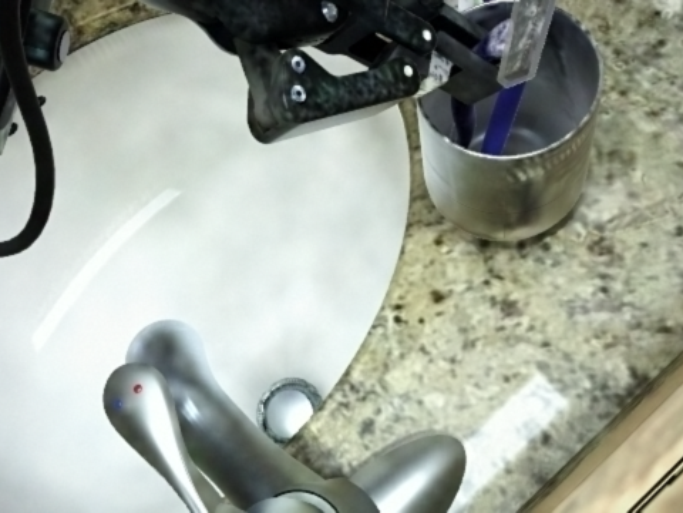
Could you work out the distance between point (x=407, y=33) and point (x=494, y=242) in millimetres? ~168 millimeters
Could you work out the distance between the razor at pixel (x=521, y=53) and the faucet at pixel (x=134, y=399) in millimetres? ~194 millimeters
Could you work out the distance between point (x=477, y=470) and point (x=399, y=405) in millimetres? ~52 millimeters
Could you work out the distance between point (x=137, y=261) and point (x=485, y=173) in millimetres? ~382 millimeters
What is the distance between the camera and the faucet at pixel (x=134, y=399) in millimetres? ~256 millimeters
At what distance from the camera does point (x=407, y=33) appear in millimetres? ~233 millimeters
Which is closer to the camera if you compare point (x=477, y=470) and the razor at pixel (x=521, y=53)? The razor at pixel (x=521, y=53)
